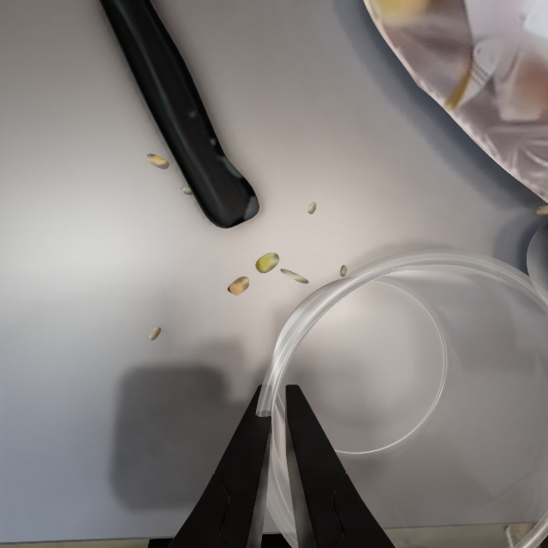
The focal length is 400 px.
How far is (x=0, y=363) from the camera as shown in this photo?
167 millimetres

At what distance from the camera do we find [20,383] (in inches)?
6.63

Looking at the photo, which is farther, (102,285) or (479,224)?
(479,224)

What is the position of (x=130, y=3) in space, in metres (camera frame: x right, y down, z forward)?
(-0.055, -0.104, 0.154)

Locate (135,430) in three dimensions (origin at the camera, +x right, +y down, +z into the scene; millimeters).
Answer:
(-61, 69, 176)

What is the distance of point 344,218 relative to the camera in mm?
183

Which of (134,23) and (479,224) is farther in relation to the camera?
(479,224)

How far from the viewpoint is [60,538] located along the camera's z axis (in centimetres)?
17.5

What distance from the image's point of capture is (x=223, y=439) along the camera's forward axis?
18.2cm

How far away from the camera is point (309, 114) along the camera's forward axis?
178mm

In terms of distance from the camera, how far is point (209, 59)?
170 millimetres

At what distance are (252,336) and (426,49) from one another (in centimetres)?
13.6

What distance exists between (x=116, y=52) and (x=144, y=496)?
7.55 inches

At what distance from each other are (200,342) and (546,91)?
0.164 m

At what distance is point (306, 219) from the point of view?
0.180 meters

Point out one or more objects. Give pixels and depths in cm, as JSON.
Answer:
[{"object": "black-handled knife", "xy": [157, 68], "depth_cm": 15.6}]

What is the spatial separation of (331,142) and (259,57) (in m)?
0.048
